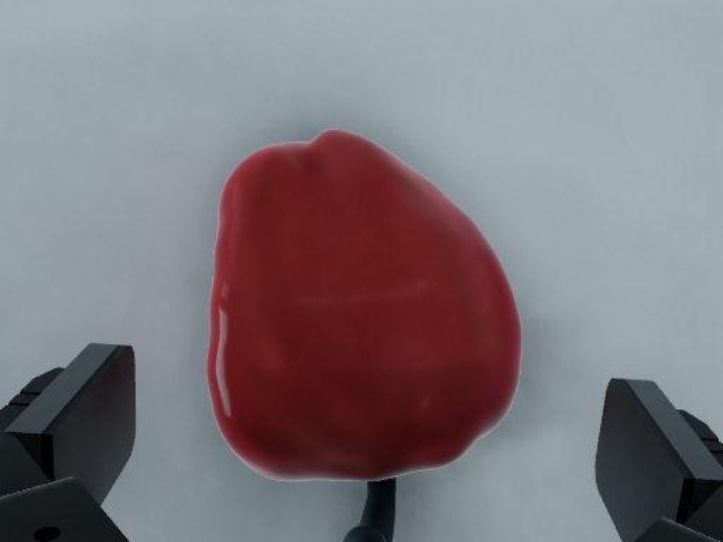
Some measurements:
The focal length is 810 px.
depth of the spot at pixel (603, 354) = 21.2 centimeters.
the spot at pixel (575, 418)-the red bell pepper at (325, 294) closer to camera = The red bell pepper at (325, 294).
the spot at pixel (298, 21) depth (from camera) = 21.7 centimeters.
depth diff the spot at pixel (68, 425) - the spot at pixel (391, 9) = -10.1 centimeters.
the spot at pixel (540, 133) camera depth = 21.5 centimeters.
